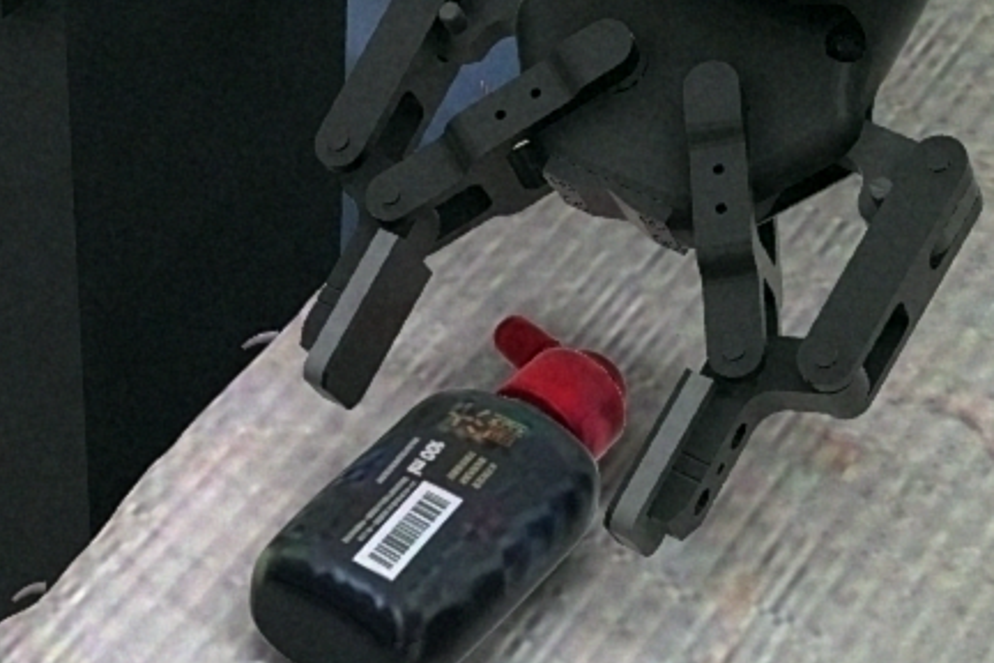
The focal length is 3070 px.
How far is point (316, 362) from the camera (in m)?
0.679
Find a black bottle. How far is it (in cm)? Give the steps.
Position in the image: (392, 620)
Opposite edges: (347, 465), (503, 621)
Size in pixels = √((503 − 347)² + (621 − 465)²) = 221 px
Real size ≈ 4.9 cm
Depth = focal length × real size / size in pixels = 3070 × 4.9 / 221 = 68.1 cm
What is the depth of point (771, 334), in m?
0.660
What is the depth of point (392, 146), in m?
0.709
